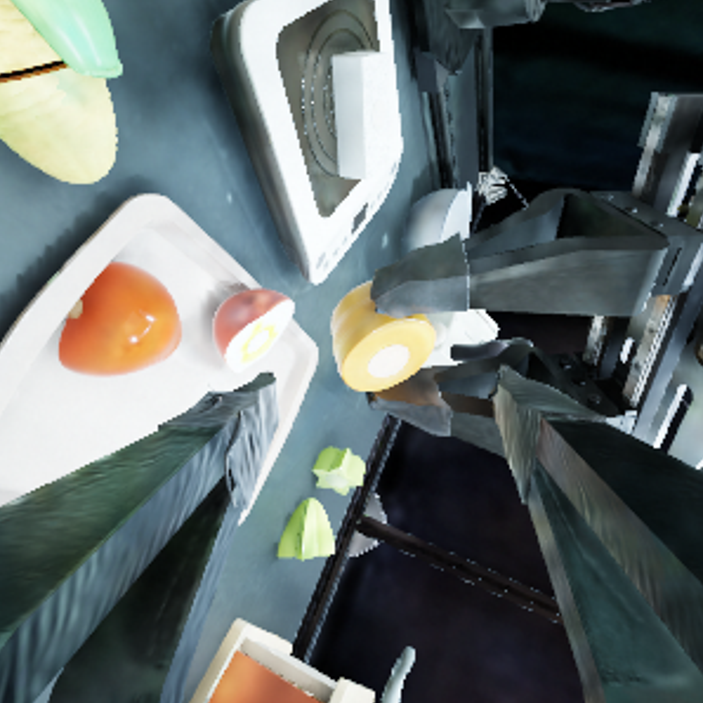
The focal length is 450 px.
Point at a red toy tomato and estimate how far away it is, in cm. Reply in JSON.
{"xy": [93, 340], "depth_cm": 18.5}
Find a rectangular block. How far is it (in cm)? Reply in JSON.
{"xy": [359, 95], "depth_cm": 26.6}
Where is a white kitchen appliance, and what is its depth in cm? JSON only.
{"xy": [312, 215], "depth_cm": 28.4}
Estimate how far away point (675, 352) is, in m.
0.148
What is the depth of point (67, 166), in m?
0.150
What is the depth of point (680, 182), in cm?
15.8
